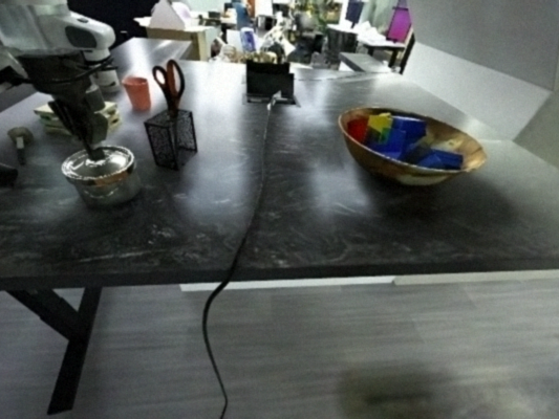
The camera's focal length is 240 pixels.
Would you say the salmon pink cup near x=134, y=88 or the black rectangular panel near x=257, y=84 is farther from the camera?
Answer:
That's the black rectangular panel.
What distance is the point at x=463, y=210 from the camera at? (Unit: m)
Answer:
I'd estimate 0.575 m.
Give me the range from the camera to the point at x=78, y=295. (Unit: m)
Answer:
Roughly 1.284 m from the viewpoint.
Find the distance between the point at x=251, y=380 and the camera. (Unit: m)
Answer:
It's about 1.101 m away.
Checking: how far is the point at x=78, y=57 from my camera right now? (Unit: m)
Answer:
That's 0.346 m.
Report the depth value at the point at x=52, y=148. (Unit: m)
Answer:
About 0.592 m from the camera.
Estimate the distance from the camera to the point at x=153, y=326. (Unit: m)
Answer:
1.218 m from the camera.
